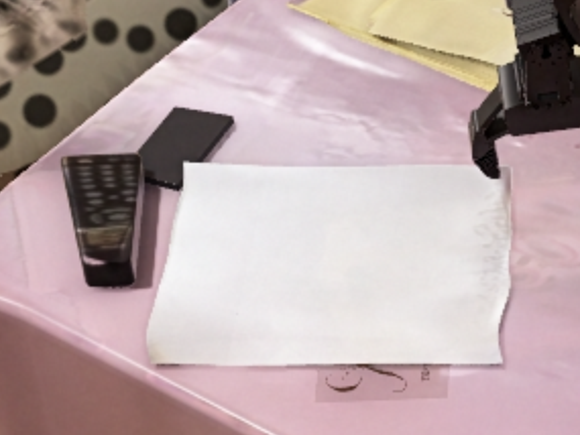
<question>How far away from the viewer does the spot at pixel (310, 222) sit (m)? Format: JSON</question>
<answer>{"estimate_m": 3.59}</answer>
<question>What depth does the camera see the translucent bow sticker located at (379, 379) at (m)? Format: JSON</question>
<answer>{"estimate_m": 3.38}</answer>
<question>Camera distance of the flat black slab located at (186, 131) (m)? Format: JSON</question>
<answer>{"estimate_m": 3.74}</answer>
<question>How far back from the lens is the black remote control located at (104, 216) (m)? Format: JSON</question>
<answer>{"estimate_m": 3.59}</answer>
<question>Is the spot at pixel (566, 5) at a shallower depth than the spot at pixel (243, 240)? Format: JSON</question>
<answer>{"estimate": true}</answer>
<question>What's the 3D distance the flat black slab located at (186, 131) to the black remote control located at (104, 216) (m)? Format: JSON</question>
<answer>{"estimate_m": 0.19}</answer>
